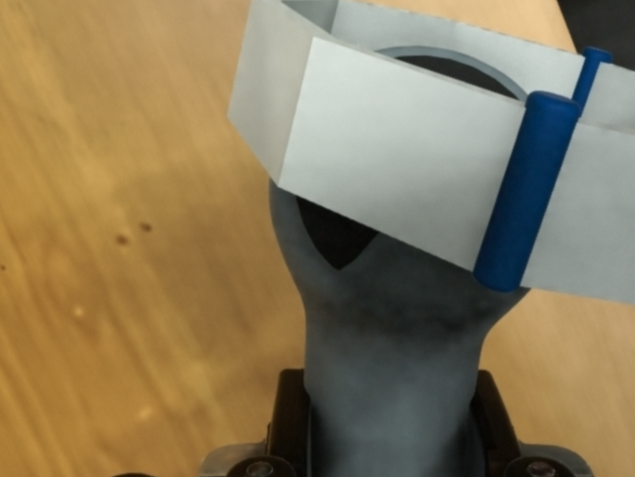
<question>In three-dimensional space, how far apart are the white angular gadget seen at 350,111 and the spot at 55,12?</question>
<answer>~7 inches</answer>
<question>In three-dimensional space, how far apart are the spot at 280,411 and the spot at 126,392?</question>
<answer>~5 inches</answer>
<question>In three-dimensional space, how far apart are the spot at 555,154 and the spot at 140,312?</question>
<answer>~8 inches</answer>
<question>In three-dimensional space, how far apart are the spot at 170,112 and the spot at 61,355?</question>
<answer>~3 inches</answer>
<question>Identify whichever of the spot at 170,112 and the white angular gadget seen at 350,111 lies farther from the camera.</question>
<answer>Farther: the spot at 170,112</answer>
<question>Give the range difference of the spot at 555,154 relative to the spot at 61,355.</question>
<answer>Depth difference is -7 inches.</answer>
